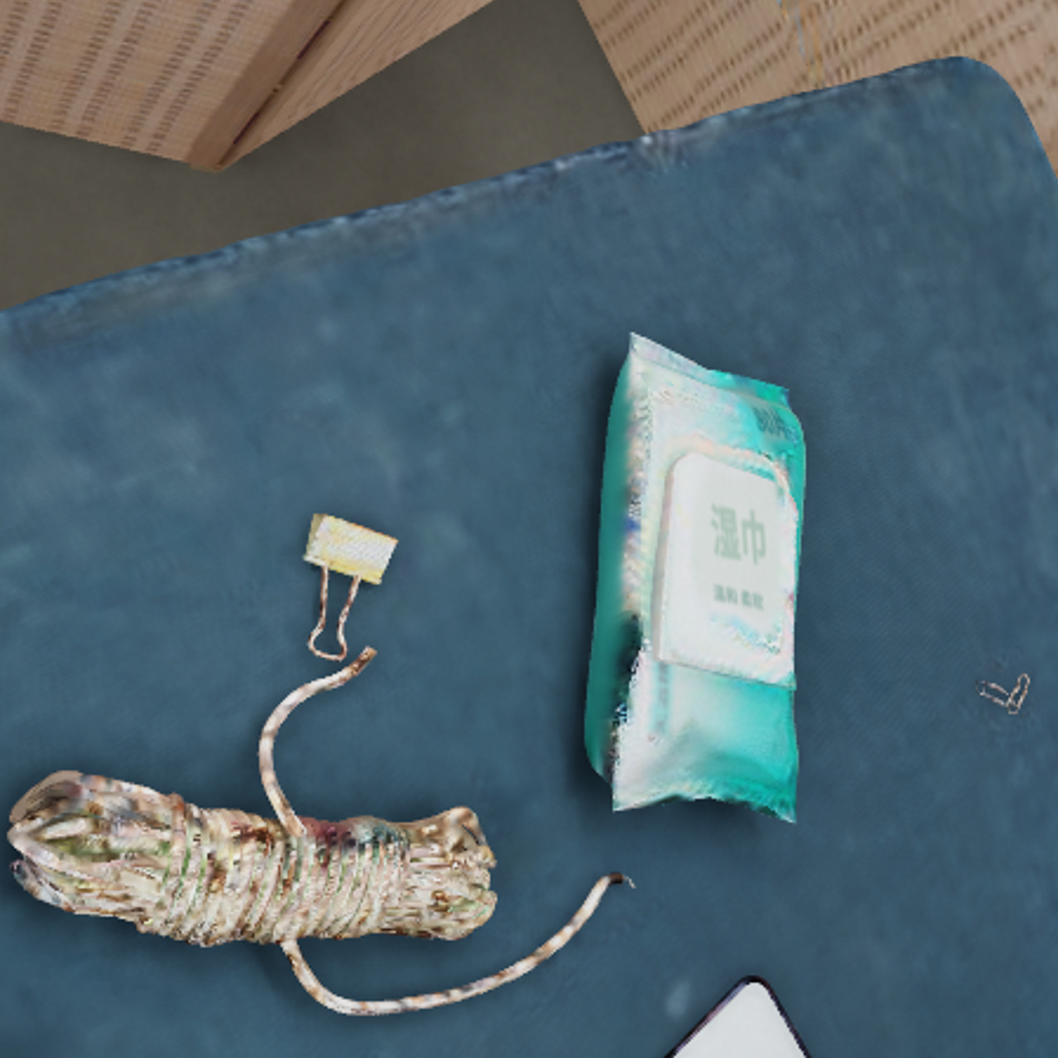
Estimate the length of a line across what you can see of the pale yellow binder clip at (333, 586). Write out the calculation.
Actual size: about 5.1 cm
Opposite edges: (311, 649), (356, 525)
Apparent size = sqrt((356 - 311)^2 + (649 - 525)^2) = 132 px
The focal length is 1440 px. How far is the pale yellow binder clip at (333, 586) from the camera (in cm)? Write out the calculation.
Distance from the camera = focal length * actual size / apparent size = 1440 * 5.1 / 132 = 55.6 cm
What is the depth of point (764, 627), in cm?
61.6
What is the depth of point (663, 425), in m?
0.618
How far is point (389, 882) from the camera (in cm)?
50.9
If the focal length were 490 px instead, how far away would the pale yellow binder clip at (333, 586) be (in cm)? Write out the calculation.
Distance from the camera = focal length * actual size / apparent size = 490 * 5.1 / 132 = 18.9 cm
